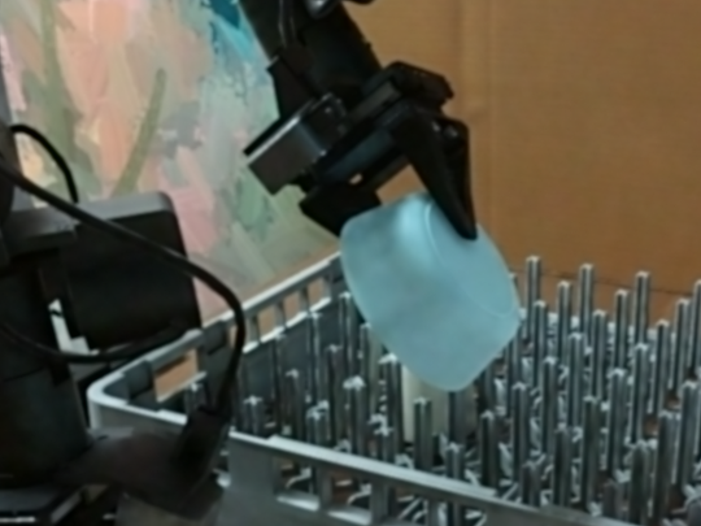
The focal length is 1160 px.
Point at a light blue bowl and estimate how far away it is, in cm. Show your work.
Pixel: (425, 266)
Opposite edges: (379, 206), (485, 366)
Apparent size = √((485 − 379)² + (366 − 206)²) = 192 px
Actual size ≈ 10.8 cm
Depth = focal length × actual size / apparent size = 1160 × 10.8 / 192 = 65.2 cm
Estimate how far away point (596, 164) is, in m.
1.243
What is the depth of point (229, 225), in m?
1.587
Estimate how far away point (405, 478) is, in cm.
69.6
